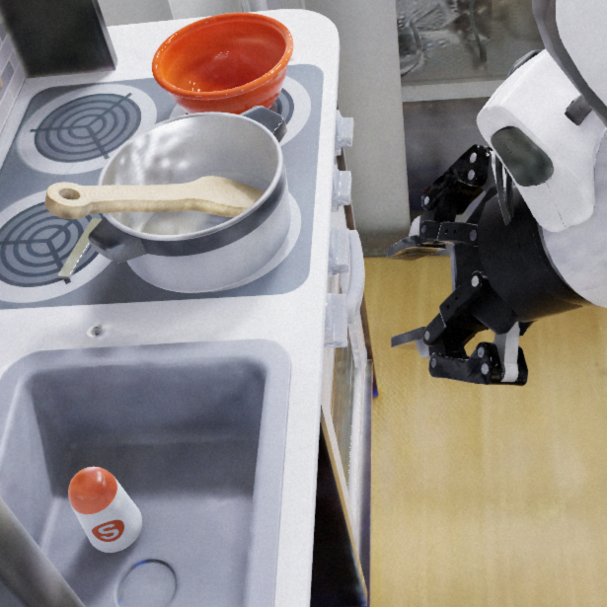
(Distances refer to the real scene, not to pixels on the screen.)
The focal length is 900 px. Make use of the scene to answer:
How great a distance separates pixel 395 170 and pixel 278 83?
655 millimetres

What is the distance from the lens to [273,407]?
1.729ft

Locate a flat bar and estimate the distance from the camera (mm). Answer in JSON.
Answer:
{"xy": [82, 245], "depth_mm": 644}

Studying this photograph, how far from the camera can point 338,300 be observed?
644 millimetres

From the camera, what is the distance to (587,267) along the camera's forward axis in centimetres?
40.5

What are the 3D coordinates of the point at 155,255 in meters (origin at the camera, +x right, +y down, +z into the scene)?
(-0.093, -0.030, 0.566)

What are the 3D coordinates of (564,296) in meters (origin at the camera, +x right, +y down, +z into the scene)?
(0.128, -0.003, 0.443)

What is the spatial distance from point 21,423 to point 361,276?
0.308 meters

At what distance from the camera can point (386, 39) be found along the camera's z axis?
1.154 metres

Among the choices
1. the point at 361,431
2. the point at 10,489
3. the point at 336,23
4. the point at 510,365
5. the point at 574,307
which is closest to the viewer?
the point at 574,307

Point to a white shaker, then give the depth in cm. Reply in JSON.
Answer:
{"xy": [115, 524], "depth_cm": 54.4}

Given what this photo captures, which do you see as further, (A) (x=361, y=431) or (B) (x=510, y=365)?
(A) (x=361, y=431)

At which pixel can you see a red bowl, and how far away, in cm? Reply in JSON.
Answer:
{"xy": [241, 75], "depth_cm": 74.5}

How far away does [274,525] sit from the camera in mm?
478

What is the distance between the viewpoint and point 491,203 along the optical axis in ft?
1.554

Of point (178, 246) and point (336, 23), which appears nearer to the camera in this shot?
point (178, 246)

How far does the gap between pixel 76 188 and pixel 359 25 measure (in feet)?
2.214

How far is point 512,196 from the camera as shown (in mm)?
446

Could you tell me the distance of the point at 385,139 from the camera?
127.8cm

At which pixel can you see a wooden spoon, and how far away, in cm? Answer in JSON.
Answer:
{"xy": [172, 198], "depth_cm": 59.2}
